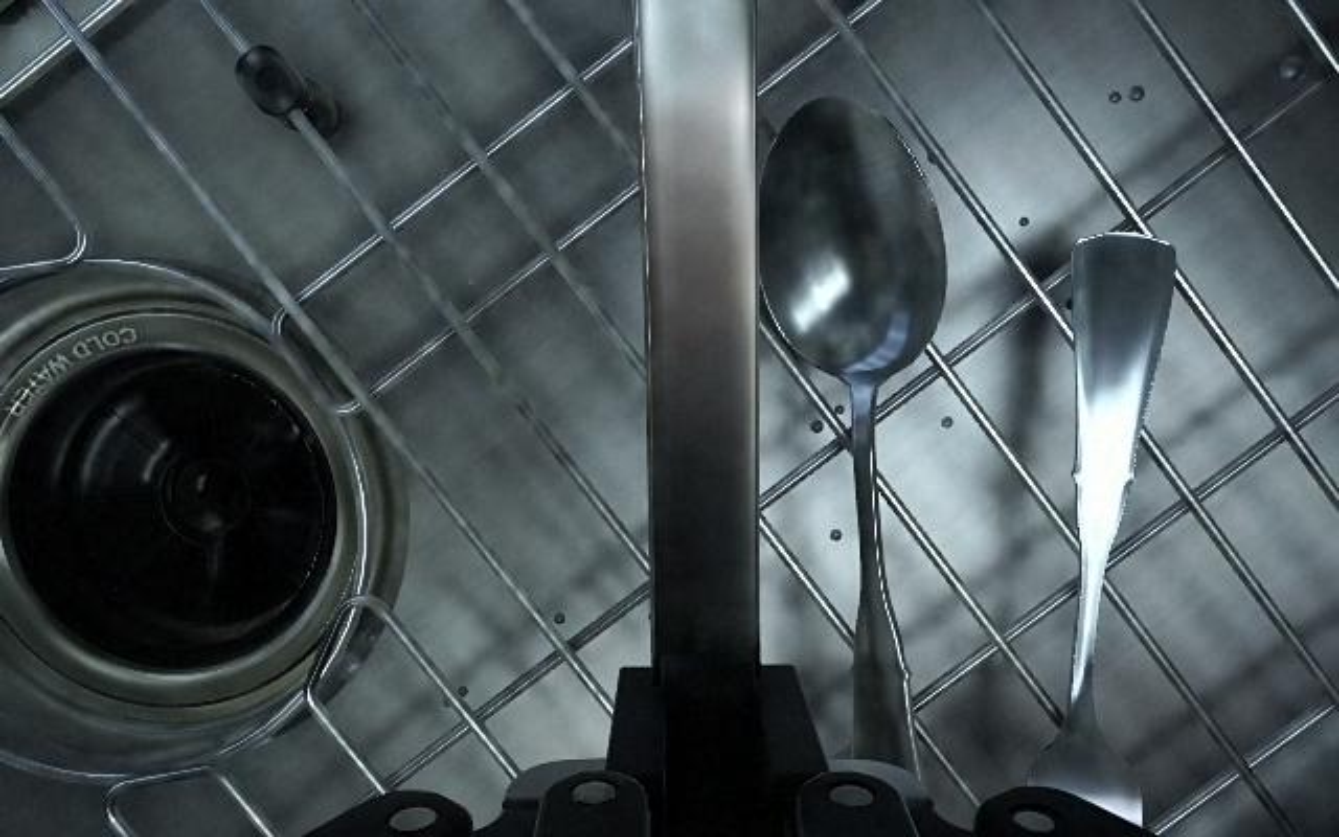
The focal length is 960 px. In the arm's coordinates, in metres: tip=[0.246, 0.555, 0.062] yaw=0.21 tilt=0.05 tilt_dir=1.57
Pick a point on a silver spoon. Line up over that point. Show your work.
Silver spoon: pixel (856, 247)
Where the gripper would land: (688, 578)
Error right in the picture: about 0.037 m
Error up in the picture: about 0.081 m
Picture right, in the arm's axes = (cos(yaw), sin(yaw)) = (cos(0.21), sin(0.21)) = (0.978, 0.208)
Picture up, in the arm's axes = (-sin(yaw), cos(yaw)) = (-0.208, 0.978)
Move = error right * picture right + error up * picture up = 0.037 * (0.978, 0.208) + 0.081 * (-0.208, 0.978) = (0.019, 0.087) m
Goal = tip + move = (0.246, 0.555) + (0.019, 0.087) = (0.265, 0.642) m
Distance to move = sqrt(0.019^2 + 0.087^2) = 0.089 m
Lined up before moving (within 0.02 m)? 0.089 >= 0.02, so no
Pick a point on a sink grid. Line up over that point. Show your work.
Sink grid: pixel (273, 93)
Where the gripper would land: (688, 578)
Error right in the picture: about -0.091 m
Error up in the picture: about 0.115 m
Picture right, in the arm's axes = (cos(yaw), sin(yaw)) = (cos(0.21), sin(0.21)) = (0.978, 0.208)
Picture up, in the arm's axes = (-sin(yaw), cos(yaw)) = (-0.208, 0.978)
Move = error right * picture right + error up * picture up = -0.091 * (0.978, 0.208) + 0.115 * (-0.208, 0.978) = (-0.113, 0.094) m
Goal = tip + move = (0.246, 0.555) + (-0.113, 0.094) = (0.133, 0.649) m
Distance to move = sqrt((-0.113)^2 + 0.094^2) = 0.147 m
Lined up before moving (within 0.02 m)? 0.147 >= 0.02, so no
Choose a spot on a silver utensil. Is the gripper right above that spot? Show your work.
Silver utensil: pixel (1107, 379)
Where the gripper would land: (688, 578)
Error right in the picture: about 0.092 m
Error up in the picture: about 0.053 m
Picture right, in the arm's axes = (cos(yaw), sin(yaw)) = (cos(0.21), sin(0.21)) = (0.978, 0.208)
Picture up, in the arm's axes = (-sin(yaw), cos(yaw)) = (-0.208, 0.978)
Move = error right * picture right + error up * picture up = 0.092 * (0.978, 0.208) + 0.053 * (-0.208, 0.978) = (0.079, 0.071) m
Goal = tip + move = (0.246, 0.555) + (0.079, 0.071) = (0.325, 0.626) m
Distance to move = sqrt(0.079^2 + 0.071^2) = 0.106 m
Lined up (within 0.02 m)? 0.106 >= 0.02, so no
